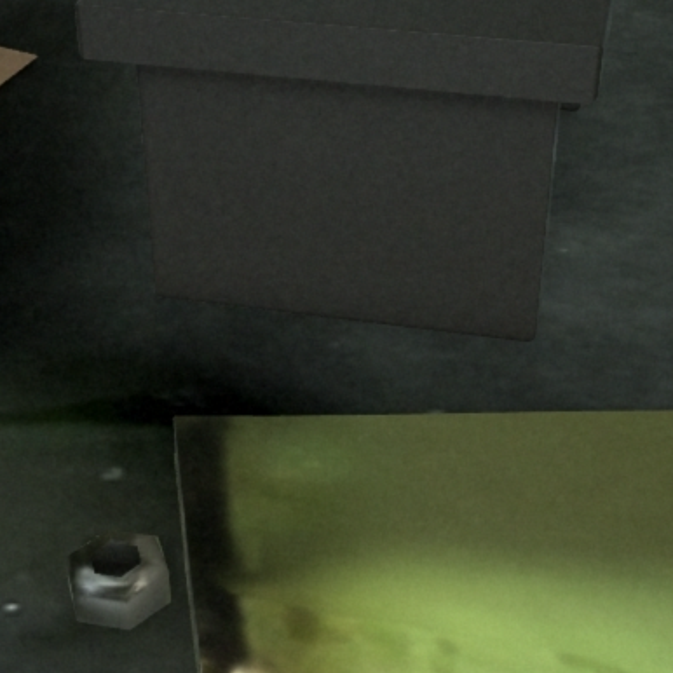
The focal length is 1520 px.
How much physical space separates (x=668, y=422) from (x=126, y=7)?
332 millimetres

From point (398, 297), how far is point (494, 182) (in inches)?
3.60

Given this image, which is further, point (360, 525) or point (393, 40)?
point (393, 40)

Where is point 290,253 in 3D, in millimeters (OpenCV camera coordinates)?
(-26, -46, 844)

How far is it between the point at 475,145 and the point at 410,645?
0.281m

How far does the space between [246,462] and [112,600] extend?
0.100 meters

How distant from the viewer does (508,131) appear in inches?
30.51

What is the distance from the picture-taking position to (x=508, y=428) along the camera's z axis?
0.733m

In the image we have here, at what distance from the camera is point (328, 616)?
0.633 m

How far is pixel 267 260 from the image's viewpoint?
33.46 inches

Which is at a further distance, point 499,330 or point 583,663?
point 499,330

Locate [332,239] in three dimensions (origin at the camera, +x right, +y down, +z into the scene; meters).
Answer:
(-0.002, -0.053, 0.833)

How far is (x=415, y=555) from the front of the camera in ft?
2.171

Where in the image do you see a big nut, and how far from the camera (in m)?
[138, 576], 0.659 m

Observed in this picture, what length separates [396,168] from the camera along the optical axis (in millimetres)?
800

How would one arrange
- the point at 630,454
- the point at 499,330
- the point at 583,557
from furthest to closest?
the point at 499,330, the point at 630,454, the point at 583,557

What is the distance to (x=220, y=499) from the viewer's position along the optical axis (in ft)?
2.282

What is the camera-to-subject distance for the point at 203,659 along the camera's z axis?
61.4cm
